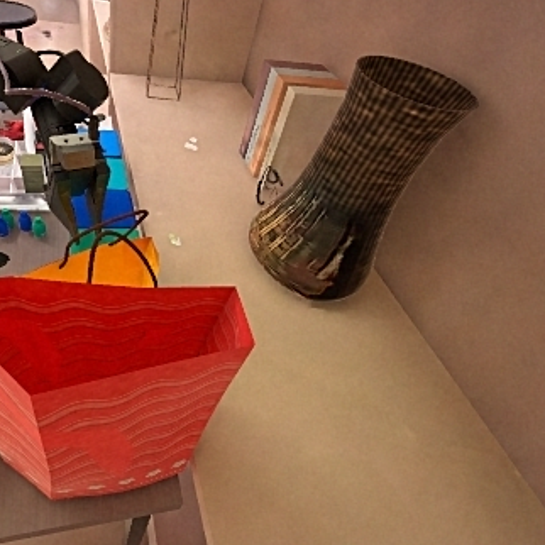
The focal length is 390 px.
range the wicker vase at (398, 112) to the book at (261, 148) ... 16.8 inches
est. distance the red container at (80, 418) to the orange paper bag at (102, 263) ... 10.7 inches
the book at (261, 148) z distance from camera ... 39.4 inches
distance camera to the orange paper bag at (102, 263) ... 19.1 inches
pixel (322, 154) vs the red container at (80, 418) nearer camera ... The red container at (80, 418)
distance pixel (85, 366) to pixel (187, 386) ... 6.3 inches
